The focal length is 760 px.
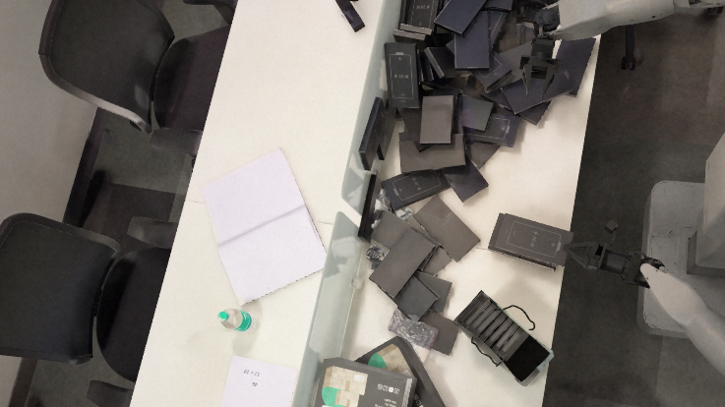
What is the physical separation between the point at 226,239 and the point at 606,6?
1.289m

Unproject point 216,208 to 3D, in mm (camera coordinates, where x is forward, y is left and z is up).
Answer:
(2399, 461, -17)

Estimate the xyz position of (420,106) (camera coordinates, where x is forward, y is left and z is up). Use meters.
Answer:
(2.207, -0.169, 0.283)

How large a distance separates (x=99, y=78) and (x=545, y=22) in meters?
1.484

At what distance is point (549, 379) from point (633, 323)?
1.175 ft

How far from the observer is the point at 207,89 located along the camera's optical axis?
2746 mm

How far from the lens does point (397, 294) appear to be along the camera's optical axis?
213.7cm

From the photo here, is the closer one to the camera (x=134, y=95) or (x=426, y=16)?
(x=426, y=16)

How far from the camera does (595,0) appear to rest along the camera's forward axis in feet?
6.361

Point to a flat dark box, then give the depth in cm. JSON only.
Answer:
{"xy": [519, 230], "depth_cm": 201.6}

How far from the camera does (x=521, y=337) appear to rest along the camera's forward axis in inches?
77.13

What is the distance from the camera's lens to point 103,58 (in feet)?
8.470

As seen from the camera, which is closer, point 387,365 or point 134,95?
point 387,365

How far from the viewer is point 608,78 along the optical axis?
115.40 inches

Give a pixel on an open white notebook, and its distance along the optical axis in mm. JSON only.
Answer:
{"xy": [258, 196], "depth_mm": 2375}

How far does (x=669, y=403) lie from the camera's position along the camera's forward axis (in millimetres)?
2602

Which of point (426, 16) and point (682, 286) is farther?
point (426, 16)

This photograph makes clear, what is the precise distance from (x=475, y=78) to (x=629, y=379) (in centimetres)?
124.6

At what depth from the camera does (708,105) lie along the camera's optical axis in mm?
2815
